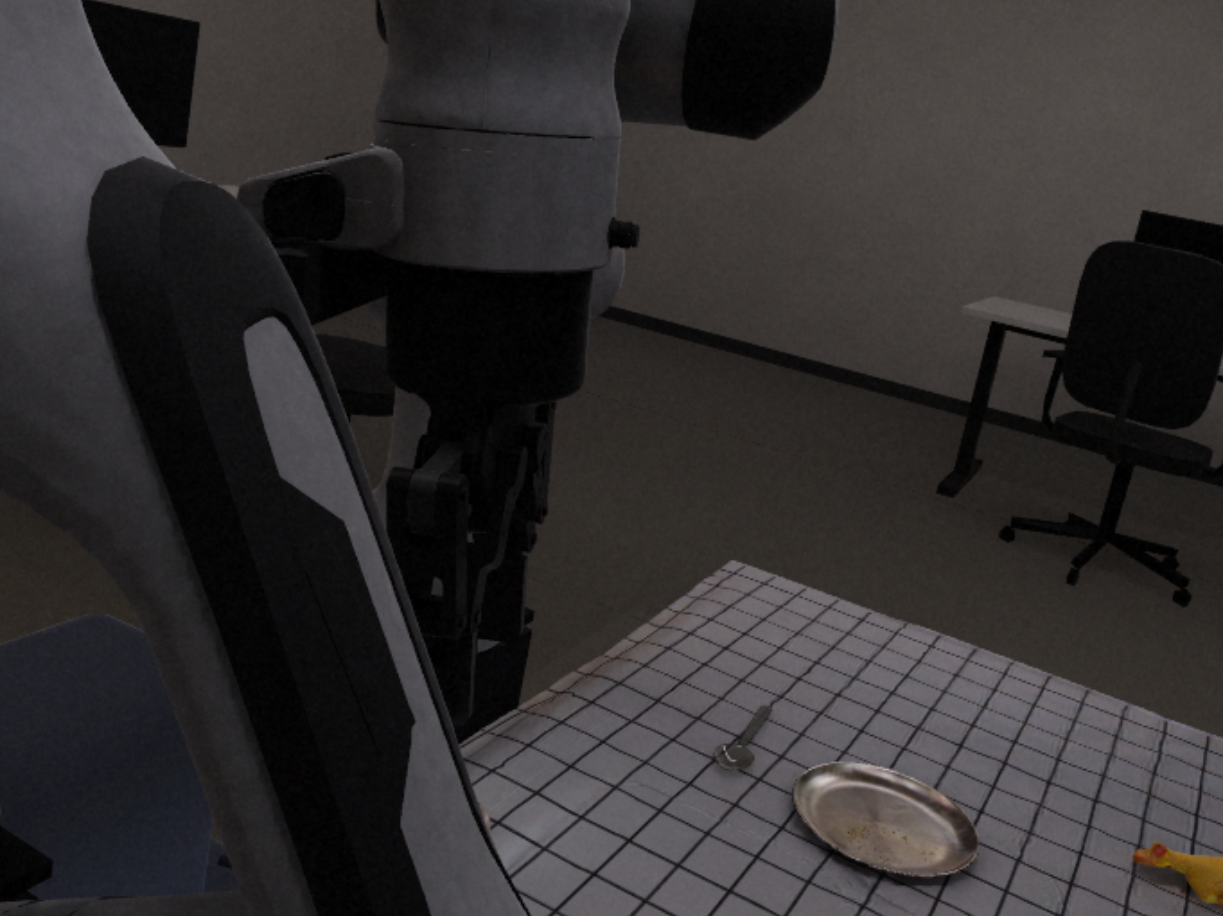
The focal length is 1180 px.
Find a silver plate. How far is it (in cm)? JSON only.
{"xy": [880, 801], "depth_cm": 90.5}
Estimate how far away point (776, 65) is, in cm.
46.3
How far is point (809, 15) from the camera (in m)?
0.463
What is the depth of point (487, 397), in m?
0.409
